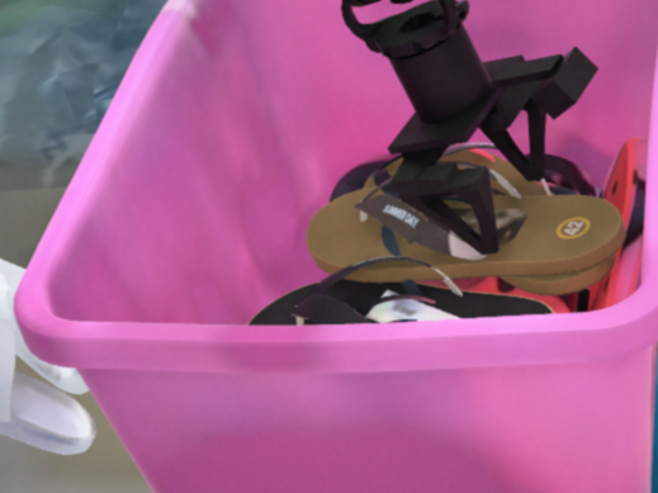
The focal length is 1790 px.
Prompt: What distance is the brown flip flop located at column 585, row 279 from the camera at (feet)?
Response: 4.2 ft

Prompt: Need depth of pixel column 607, row 27 from the camera. [feet]
Response: 4.7 ft

Prompt: Estimate how far from the lens pixel column 460, row 478 is. [feet]
Response: 3.6 ft

